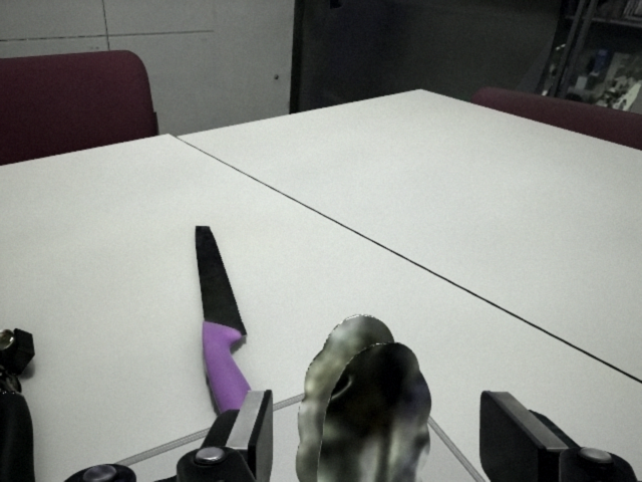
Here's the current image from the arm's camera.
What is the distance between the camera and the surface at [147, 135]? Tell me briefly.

53.6in, roughly.

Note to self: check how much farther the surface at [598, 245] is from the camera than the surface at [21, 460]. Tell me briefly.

Roughly 13.2in.

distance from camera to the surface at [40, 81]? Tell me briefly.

I'd estimate 44.9in.

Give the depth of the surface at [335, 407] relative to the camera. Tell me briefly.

It's about 5.4in away.

